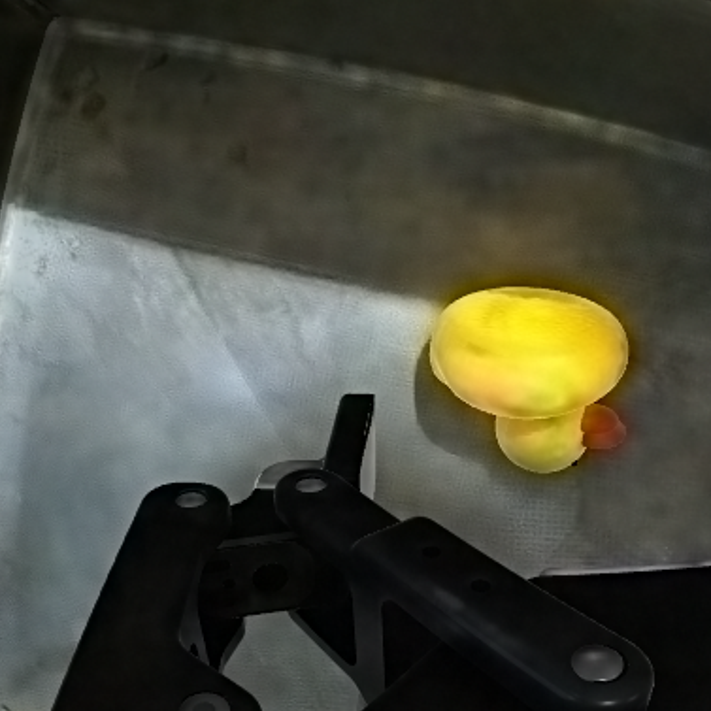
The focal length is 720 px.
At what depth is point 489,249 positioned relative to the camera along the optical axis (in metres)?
0.280

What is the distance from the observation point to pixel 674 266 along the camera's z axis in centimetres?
27.4

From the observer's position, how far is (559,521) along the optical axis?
0.968 feet

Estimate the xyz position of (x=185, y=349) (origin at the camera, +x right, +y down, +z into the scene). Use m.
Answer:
(-0.072, -0.002, 0.297)

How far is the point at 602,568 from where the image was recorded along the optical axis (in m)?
0.094

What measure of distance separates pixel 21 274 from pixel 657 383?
0.281m

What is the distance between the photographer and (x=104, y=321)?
29.8 centimetres

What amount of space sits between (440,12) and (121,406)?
8.17 inches

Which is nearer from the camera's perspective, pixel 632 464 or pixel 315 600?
pixel 315 600

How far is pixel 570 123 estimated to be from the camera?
0.269 m

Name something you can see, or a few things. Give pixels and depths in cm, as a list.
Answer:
- yellow rubber duck [536, 332]: 23.6 cm

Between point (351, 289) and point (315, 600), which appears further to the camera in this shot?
point (351, 289)

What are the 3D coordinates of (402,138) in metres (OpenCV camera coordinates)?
(0.018, -0.087, 0.277)

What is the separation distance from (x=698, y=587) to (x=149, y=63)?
0.284 meters

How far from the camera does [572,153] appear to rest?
27.1cm

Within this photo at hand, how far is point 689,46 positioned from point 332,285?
167mm

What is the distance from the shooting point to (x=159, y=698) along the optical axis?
0.231 ft

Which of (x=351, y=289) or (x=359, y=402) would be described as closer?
(x=359, y=402)
